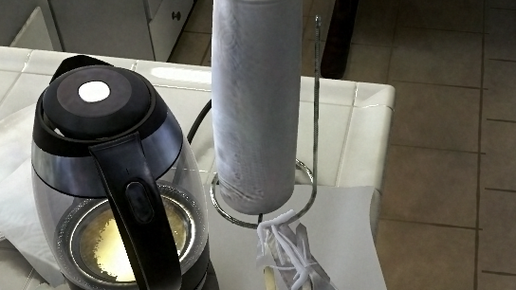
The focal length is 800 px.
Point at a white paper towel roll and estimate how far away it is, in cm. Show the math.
Position in the image: (273, 49)
Opposite edges: (211, 90), (299, 92)
Size in pixels = √((299 − 211)² + (92 − 90)²) = 88 px
Actual size ≈ 9.1 cm
Distance = focal length × actual size / size in pixels = 800 × 9.1 / 88 = 82.7 cm
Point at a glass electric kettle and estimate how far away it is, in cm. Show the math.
Position in the image: (116, 250)
Opposite edges: (35, 205), (197, 164)
Size in pixels = √((197 − 35)² + (205 − 164)²) = 167 px
Actual size ≈ 15.0 cm
Distance = focal length × actual size / size in pixels = 800 × 15.0 / 167 = 71.9 cm
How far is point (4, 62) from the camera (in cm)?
112.0
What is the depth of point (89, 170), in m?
0.675
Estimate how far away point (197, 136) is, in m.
1.022
